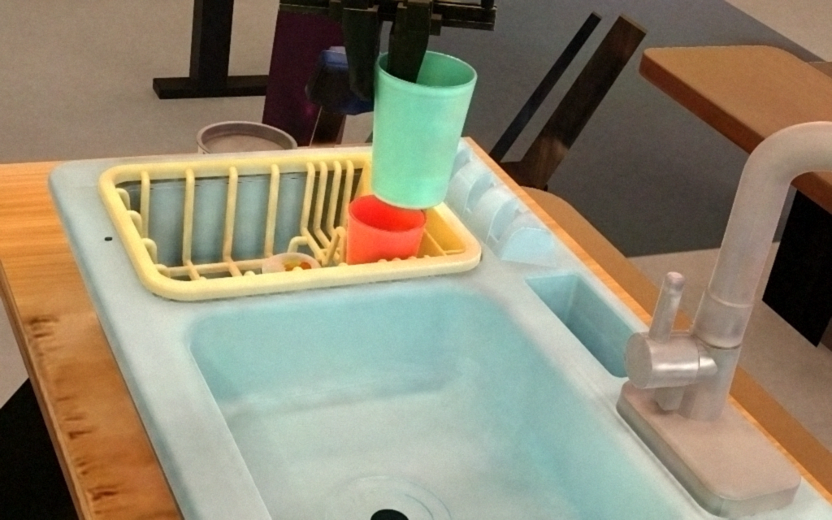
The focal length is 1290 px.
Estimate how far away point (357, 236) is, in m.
0.684
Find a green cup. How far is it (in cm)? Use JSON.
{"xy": [408, 179], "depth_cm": 62.8}
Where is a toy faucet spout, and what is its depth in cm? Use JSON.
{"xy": [718, 309], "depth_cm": 55.5}
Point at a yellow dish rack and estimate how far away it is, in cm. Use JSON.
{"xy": [436, 248], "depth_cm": 69.7}
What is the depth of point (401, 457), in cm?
63.2
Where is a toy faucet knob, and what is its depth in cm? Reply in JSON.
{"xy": [669, 350], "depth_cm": 55.8}
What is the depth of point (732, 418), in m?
0.587
